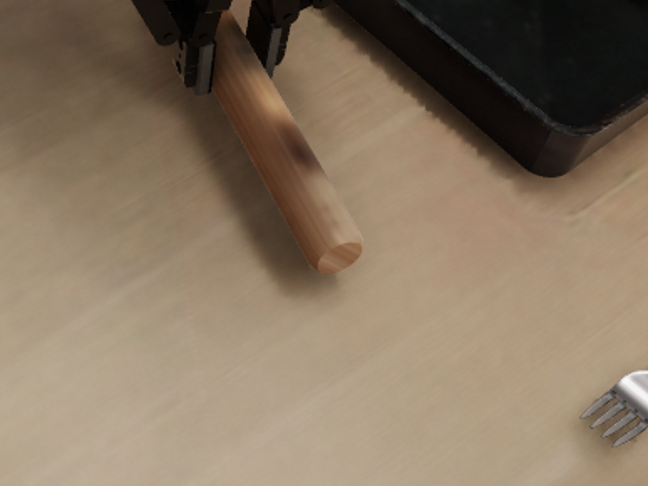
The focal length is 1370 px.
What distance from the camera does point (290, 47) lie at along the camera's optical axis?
728 millimetres

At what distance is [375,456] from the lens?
59.2cm

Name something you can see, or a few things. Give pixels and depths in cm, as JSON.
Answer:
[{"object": "silver fork", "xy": [635, 389], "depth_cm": 63.0}, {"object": "wooden rolling pin", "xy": [253, 94], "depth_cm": 65.1}]

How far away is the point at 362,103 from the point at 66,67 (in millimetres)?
154

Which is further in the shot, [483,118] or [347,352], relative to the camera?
[483,118]

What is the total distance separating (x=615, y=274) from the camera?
0.671 m

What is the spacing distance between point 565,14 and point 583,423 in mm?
252

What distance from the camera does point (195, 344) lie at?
2.005ft

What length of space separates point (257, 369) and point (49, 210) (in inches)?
5.05

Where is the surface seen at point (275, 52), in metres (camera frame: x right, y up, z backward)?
(-0.024, 0.093, -0.673)

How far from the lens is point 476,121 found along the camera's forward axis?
0.710 meters

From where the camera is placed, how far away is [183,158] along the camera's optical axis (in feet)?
2.209

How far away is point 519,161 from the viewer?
27.54 inches

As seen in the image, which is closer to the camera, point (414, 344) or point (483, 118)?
point (414, 344)

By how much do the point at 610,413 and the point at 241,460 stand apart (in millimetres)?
164

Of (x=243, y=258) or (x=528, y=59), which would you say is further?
(x=528, y=59)

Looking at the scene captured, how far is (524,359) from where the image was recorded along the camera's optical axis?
634mm

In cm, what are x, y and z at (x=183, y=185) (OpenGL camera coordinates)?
(-6.9, 2.8, -66.3)
